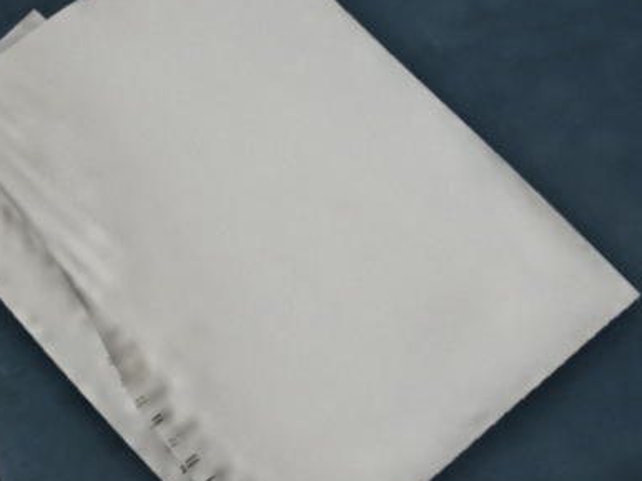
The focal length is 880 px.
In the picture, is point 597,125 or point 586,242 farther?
point 597,125

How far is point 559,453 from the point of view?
0.909ft

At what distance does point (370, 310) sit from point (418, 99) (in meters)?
0.092

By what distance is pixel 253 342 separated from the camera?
0.273 meters

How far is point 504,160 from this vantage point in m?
0.327

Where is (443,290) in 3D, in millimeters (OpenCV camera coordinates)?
(40, 16, 286)

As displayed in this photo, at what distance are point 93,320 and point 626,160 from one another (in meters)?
0.201

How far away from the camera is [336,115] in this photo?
31.4cm

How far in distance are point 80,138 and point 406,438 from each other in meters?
0.145

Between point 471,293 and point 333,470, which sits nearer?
point 333,470

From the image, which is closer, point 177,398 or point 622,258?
point 177,398

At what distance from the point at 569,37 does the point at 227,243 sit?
0.171 metres

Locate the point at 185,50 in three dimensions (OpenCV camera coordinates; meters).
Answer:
(-0.048, -0.068, 0.313)

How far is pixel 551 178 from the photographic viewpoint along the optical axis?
32.4 cm

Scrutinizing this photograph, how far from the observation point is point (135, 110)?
0.297 metres

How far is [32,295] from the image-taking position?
11.11 inches

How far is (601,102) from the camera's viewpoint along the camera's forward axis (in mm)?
341

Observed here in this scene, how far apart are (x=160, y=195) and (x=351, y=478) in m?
0.109

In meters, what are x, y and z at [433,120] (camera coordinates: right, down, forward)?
(0.041, -0.044, 0.324)

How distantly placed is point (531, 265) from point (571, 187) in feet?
0.142

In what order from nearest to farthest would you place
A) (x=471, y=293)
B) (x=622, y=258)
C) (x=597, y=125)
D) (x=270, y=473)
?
(x=270, y=473)
(x=471, y=293)
(x=622, y=258)
(x=597, y=125)

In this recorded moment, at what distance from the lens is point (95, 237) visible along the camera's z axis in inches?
11.31

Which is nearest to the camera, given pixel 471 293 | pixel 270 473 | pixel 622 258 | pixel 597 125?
pixel 270 473
